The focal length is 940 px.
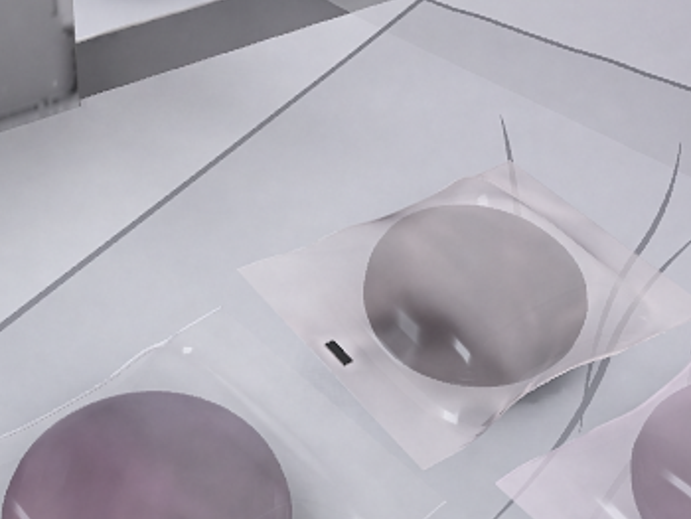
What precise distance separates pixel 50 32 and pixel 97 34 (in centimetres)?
3.6

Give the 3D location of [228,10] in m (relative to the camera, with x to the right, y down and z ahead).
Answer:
(-0.037, -0.078, 0.300)

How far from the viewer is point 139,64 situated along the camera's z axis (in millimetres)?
287

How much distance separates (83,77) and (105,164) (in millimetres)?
51

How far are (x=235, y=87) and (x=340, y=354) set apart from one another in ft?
0.39

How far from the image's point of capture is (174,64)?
0.30m

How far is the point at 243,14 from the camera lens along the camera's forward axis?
0.31 m

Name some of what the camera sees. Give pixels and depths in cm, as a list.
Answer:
- grey packaged disc (476, 253): 19.2 cm

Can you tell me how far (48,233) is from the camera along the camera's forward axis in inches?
8.43

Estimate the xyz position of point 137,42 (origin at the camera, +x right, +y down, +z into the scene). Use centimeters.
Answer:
(-6.2, -6.5, 28.2)

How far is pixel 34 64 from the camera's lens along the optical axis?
0.24 metres

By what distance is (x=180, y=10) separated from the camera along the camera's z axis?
0.942 ft

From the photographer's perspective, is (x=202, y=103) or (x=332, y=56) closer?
(x=202, y=103)

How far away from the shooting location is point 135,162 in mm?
239

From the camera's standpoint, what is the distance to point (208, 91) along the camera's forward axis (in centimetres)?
26.8

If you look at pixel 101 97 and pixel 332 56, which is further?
pixel 332 56

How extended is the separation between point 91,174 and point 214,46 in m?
0.09
